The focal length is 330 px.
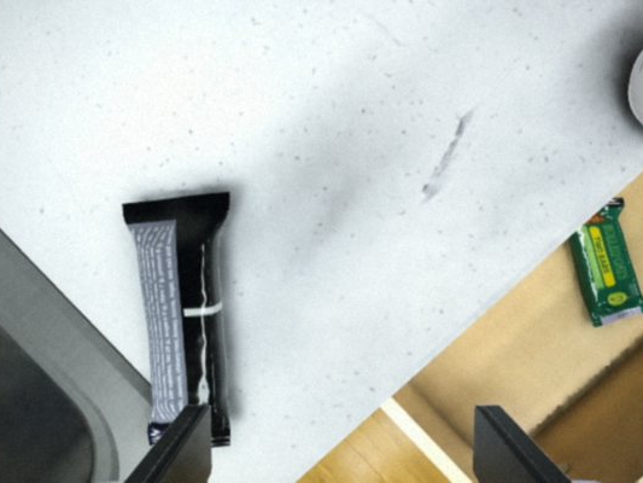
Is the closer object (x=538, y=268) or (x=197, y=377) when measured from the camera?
(x=197, y=377)

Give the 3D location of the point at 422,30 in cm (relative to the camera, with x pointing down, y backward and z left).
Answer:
(-11.4, -17.9, -5.5)

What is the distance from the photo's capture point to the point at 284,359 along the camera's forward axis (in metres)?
0.194

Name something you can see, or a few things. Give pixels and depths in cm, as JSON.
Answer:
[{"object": "black snack bar", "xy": [186, 260], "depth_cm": 17.3}, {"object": "green snack bar", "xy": [604, 238], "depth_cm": 30.3}]

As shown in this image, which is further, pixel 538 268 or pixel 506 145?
pixel 538 268

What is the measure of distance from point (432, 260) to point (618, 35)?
0.506ft

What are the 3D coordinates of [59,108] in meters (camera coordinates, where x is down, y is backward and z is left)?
(-0.076, -0.195, 0.149)

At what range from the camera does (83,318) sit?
0.656 ft

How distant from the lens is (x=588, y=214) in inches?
7.01

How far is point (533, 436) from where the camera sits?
33.9cm

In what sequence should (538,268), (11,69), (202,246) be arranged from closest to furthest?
1. (202,246)
2. (11,69)
3. (538,268)

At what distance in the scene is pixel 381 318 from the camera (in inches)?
7.43

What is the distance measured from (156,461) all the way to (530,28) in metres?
0.242

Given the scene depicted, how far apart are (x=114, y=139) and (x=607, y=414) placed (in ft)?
1.490

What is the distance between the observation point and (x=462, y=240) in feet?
0.601

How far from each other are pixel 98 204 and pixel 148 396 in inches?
4.54

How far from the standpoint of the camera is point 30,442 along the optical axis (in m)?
0.344

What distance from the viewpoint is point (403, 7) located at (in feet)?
0.587
